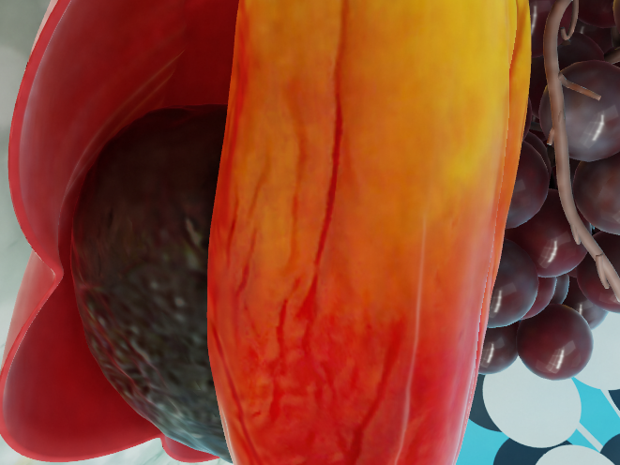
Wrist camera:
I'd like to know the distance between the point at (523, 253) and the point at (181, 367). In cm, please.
approx. 7.0cm
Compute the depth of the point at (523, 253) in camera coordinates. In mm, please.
approx. 163mm
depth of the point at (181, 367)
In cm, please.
approx. 16.2cm
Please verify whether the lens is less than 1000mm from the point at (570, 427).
yes
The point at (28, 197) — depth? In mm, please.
approx. 119mm
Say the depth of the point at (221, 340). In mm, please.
approx. 127mm
